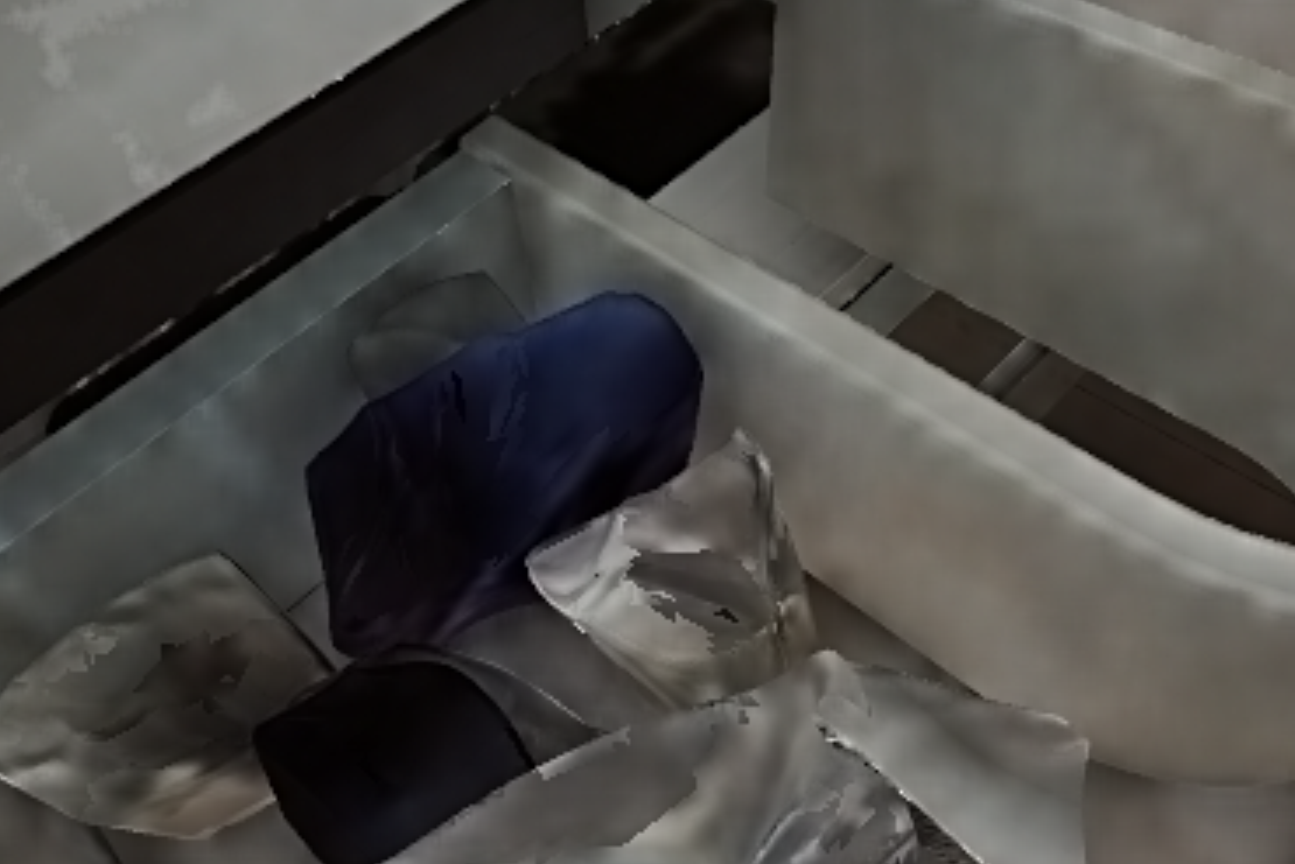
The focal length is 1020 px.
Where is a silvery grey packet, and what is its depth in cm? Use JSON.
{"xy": [148, 750], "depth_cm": 17.5}
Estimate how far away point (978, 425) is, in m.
0.166
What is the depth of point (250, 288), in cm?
51.3
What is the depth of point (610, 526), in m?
0.182
